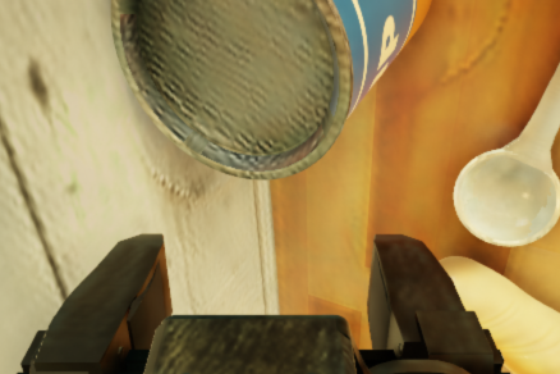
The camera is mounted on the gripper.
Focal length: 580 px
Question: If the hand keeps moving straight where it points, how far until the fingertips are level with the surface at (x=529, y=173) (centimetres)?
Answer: 5.5 cm

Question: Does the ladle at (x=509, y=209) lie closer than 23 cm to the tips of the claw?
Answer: Yes

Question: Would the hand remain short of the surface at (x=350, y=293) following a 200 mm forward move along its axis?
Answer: No

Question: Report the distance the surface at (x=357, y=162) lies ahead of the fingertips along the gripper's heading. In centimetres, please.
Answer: 8.8 cm

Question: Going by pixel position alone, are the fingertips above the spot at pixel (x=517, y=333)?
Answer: Yes

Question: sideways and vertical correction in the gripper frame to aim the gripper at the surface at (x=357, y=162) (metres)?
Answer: 0.035 m right; 0.014 m down

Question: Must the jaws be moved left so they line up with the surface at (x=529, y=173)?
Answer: No

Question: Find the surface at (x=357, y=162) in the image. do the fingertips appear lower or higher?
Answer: Lower

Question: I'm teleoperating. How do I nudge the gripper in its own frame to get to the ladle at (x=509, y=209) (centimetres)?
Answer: 8.7 cm right; 1.6 cm down; 5.4 cm forward

